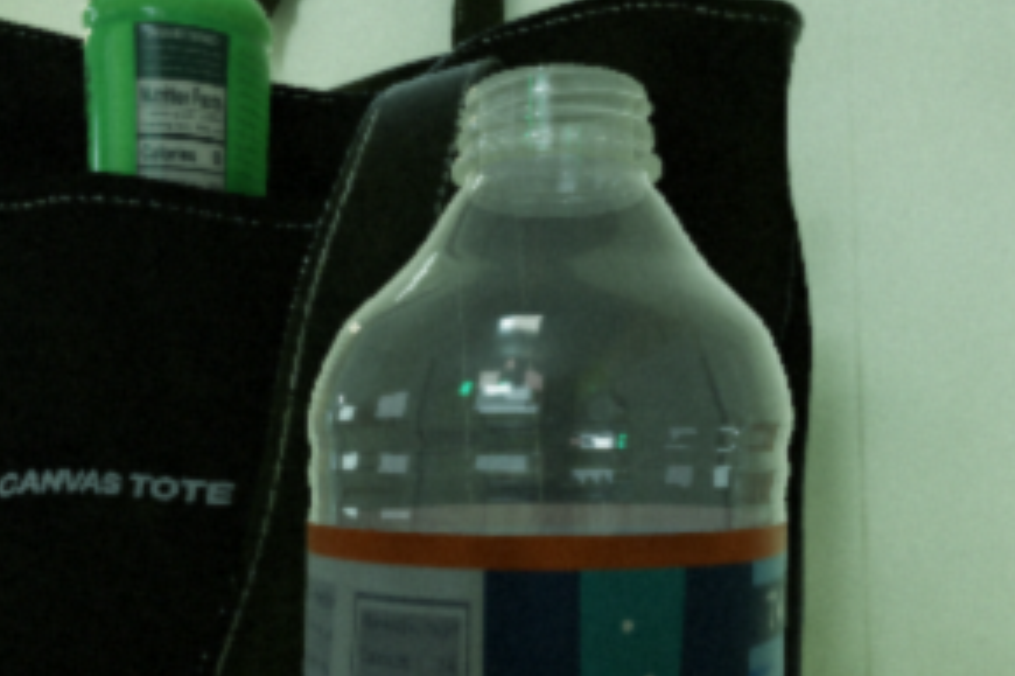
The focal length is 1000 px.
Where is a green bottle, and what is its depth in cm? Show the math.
Position in the image: (162, 57)
Edge pixels: (84, 28), (268, 28)
Apparent size = 268 - 84 = 184 px
Physical size ≈ 6.1 cm
Depth = focal length * physical size / apparent size = 1000 * 6.1 / 184 = 33.2 cm
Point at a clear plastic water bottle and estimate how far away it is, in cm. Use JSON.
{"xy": [603, 369], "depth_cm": 11.0}
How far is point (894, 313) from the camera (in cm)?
49.4
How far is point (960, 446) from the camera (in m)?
0.481
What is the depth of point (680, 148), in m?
0.357
